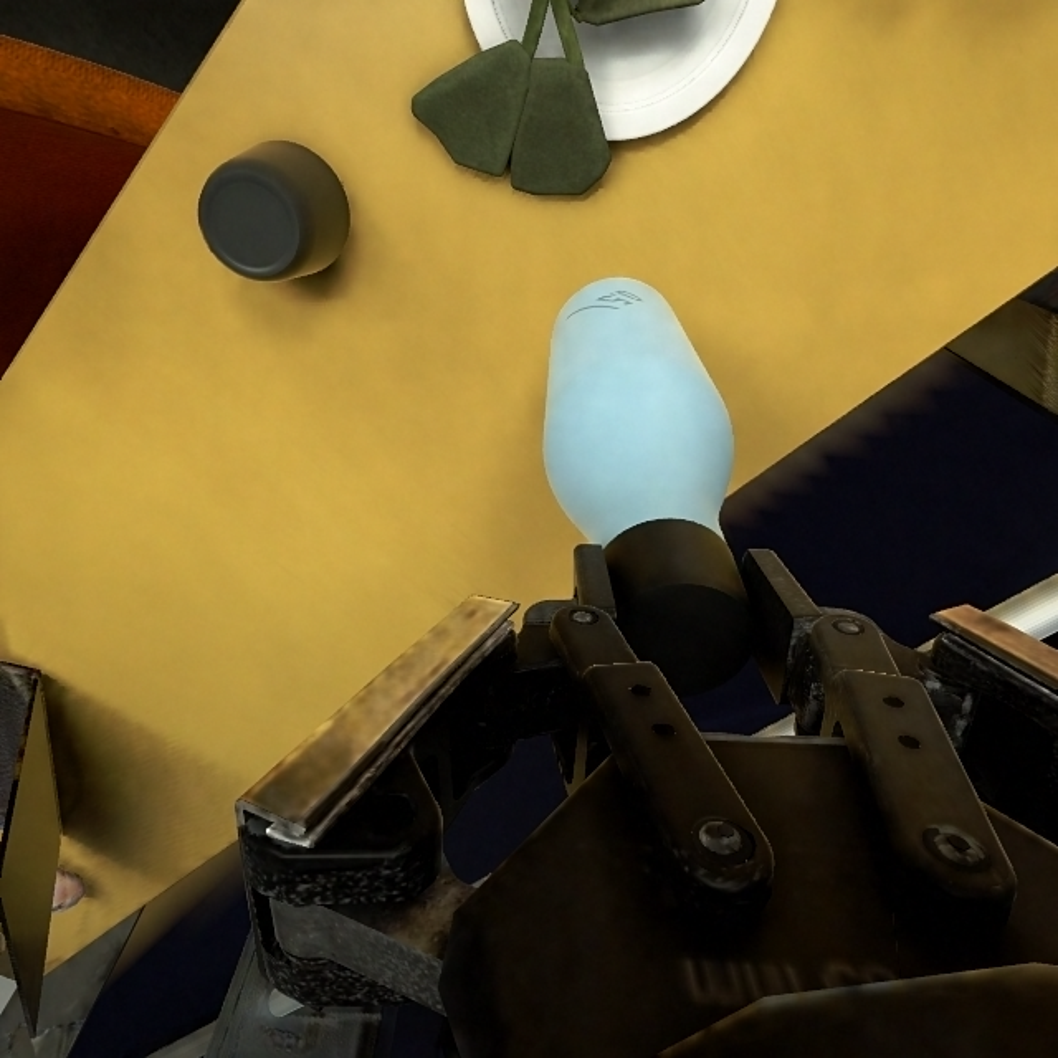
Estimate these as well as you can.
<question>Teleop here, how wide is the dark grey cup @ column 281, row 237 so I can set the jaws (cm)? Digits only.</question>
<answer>9.4</answer>
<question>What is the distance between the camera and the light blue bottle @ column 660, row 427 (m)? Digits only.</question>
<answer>0.202</answer>
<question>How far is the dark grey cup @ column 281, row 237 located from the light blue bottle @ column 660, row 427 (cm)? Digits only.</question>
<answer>28.7</answer>
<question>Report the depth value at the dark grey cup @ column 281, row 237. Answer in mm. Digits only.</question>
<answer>377</answer>
